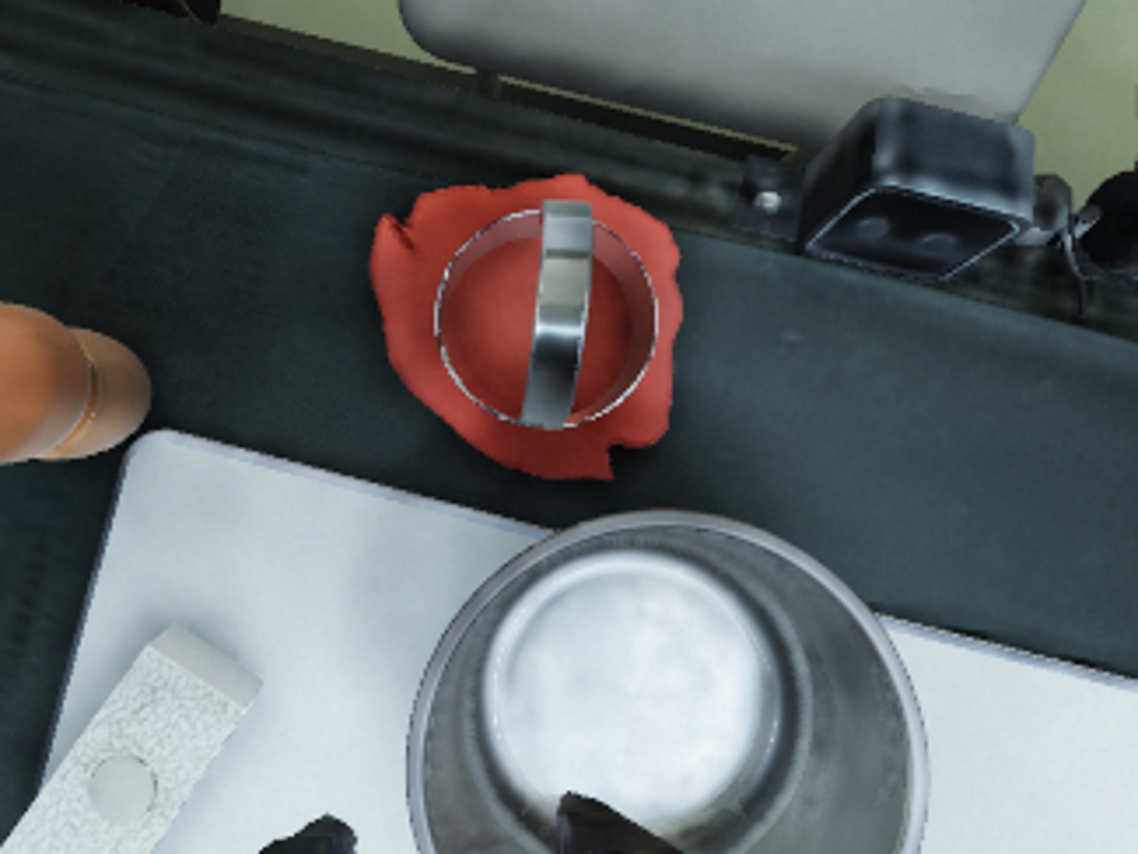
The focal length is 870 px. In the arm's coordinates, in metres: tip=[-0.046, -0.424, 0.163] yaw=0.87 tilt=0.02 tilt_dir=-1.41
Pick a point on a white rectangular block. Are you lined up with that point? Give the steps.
White rectangular block: pixel (169, 754)
Going straight down, the gripper lands at: (465, 685)
Offset right in the image ≈ -0.079 m
Offset up in the image ≈ -0.014 m
Image right, in the arm's axes = (cos(yaw), sin(yaw)) = (cos(0.87), sin(0.87)) = (0.645, 0.764)
Image up, in the arm's axes = (-sin(yaw), cos(yaw)) = (-0.764, 0.645)
Move = offset right * image right + offset up * image up = -0.079 * (0.645, 0.764) + (-0.014) * (-0.764, 0.645) = (-0.040, -0.069) m
Target = tip + move = (-0.046, -0.424) + (-0.040, -0.069) = (-0.086, -0.493) m
Distance to move = sqrt((-0.040)^2 + (-0.069)^2) = 0.080 m
Lined up (within 0.02 m)? 0.080 >= 0.02, so no
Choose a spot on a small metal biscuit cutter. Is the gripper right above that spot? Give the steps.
Small metal biscuit cutter: pixel (544, 386)
Going straight down, the gripper lands at: (465, 685)
Offset right in the image ≈ 0.018 m
Offset up in the image ≈ 0.084 m
Image right, in the arm's axes = (cos(yaw), sin(yaw)) = (cos(0.87), sin(0.87)) = (0.645, 0.764)
Image up, in the arm's axes = (-sin(yaw), cos(yaw)) = (-0.764, 0.645)
Move = offset right * image right + offset up * image up = 0.018 * (0.645, 0.764) + 0.084 * (-0.764, 0.645) = (-0.053, 0.068) m
Target = tip + move = (-0.046, -0.424) + (-0.053, 0.068) = (-0.099, -0.356) m
Distance to move = sqrt((-0.053)^2 + 0.068^2) = 0.086 m
Lined up (within 0.02 m)? 0.086 >= 0.02, so no
